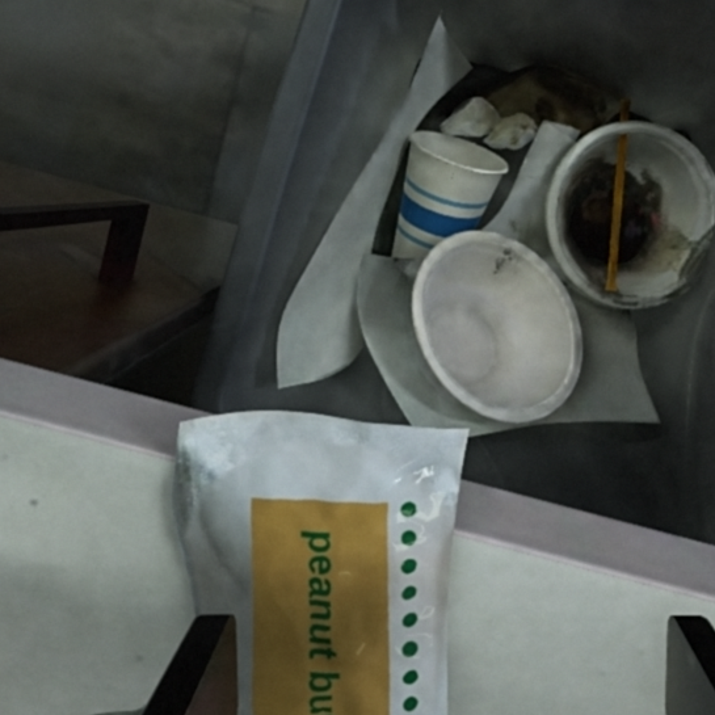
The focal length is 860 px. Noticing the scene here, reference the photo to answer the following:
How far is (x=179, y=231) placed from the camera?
0.782m

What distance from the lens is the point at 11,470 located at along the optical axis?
0.710ft

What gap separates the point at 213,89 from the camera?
40.73 inches

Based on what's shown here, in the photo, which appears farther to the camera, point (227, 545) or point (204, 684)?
point (227, 545)

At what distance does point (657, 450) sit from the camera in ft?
2.315

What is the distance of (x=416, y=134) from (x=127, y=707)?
573mm

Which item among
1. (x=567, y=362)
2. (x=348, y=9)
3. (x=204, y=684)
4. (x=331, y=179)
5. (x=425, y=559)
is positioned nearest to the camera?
(x=204, y=684)

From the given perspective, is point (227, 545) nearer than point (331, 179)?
Yes

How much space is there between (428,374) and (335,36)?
0.286 m

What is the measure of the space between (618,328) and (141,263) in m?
0.379

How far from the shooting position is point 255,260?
20.47 inches

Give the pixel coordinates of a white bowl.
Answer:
(497, 370)

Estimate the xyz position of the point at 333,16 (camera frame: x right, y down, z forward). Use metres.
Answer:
(-0.014, -0.199, 0.487)

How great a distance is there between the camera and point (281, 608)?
21.0cm

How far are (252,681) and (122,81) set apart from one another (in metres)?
0.959

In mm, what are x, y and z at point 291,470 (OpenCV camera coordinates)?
(-15, 26, 208)

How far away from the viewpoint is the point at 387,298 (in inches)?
27.25

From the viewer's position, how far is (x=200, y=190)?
1.061 metres
